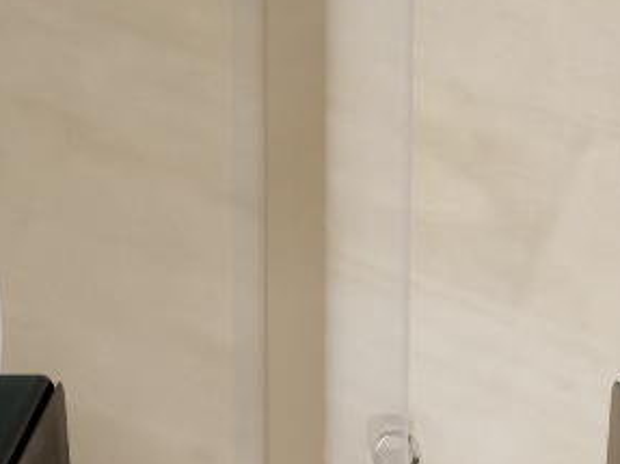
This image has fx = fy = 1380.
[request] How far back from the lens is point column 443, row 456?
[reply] roughly 25.1 cm
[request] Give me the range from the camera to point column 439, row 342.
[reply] roughly 24.8 cm
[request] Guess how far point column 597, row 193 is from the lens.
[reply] roughly 24.4 cm
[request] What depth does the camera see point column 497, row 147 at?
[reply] roughly 24.4 cm
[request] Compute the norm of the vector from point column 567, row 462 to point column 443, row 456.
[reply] roughly 2.3 cm
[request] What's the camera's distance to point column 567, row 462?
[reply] roughly 25.0 cm
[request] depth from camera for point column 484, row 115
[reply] roughly 24.4 cm
